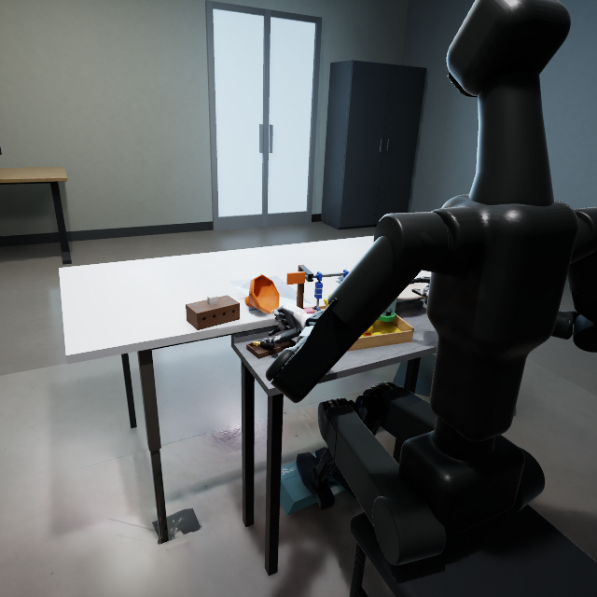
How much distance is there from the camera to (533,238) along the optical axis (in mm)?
708

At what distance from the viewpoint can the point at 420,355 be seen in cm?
129.1

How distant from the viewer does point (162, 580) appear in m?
1.331

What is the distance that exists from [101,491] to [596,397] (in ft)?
7.738

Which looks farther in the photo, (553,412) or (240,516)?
(553,412)

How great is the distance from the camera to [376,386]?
1416 mm

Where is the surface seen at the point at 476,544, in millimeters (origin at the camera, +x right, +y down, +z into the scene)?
(399, 552, 1008)

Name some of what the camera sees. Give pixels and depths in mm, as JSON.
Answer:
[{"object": "brown block", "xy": [225, 312], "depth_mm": 1247}, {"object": "funnel", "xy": [259, 299], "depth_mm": 1376}]

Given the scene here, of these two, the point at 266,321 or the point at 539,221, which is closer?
the point at 539,221

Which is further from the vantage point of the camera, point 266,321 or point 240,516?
point 240,516

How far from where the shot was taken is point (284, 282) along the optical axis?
1.580m

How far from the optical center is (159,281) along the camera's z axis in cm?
153.9

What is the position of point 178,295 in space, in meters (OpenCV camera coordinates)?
(-0.383, -0.010, 1.433)

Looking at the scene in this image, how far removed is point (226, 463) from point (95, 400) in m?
0.769

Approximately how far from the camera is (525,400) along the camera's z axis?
89.06 inches

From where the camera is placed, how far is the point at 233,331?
1.258 m

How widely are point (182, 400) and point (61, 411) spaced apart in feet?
1.746

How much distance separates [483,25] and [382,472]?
0.896 metres
